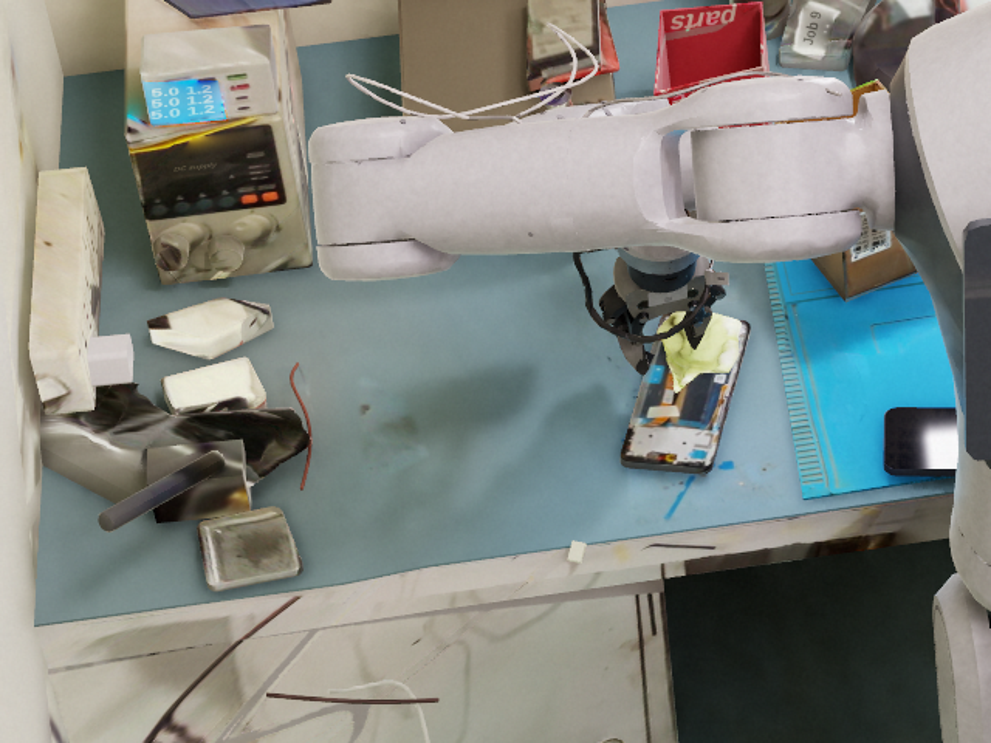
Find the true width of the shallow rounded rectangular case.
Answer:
about 0.08 m
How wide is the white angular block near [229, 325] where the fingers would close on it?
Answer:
about 0.05 m
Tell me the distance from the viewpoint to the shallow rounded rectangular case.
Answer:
about 2.83 m
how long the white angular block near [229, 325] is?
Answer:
about 0.10 m
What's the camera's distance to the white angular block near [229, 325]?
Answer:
about 2.97 m
